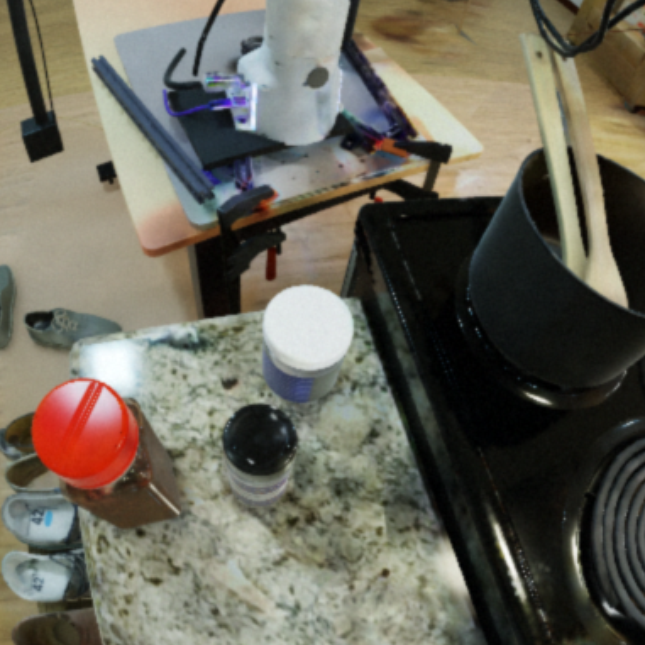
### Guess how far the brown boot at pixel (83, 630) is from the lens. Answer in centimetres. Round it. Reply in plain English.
Seen from the camera, the brown boot at pixel (83, 630) lies at a depth of 48 cm.

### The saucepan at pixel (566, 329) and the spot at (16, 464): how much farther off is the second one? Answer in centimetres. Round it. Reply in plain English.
The depth of the spot at (16, 464) exceeds that of the saucepan at pixel (566, 329) by 36 cm.

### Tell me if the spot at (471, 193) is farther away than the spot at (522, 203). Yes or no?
yes

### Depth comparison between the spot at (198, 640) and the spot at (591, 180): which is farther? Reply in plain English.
For the spot at (198, 640) versus the spot at (591, 180), the deeper object is the spot at (591, 180).

